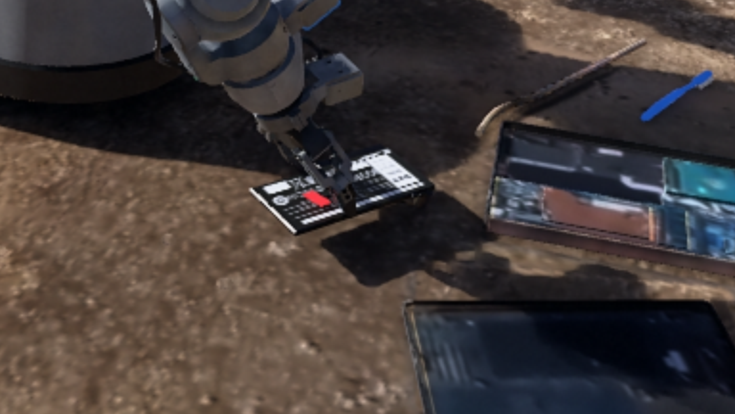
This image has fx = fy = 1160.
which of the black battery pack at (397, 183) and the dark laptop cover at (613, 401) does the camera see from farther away the black battery pack
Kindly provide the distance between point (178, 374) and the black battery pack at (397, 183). 0.325 metres
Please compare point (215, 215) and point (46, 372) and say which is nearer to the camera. point (46, 372)
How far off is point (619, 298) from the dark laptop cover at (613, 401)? 0.154 metres
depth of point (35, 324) 1.068 metres
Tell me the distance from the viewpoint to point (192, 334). 1.077 metres
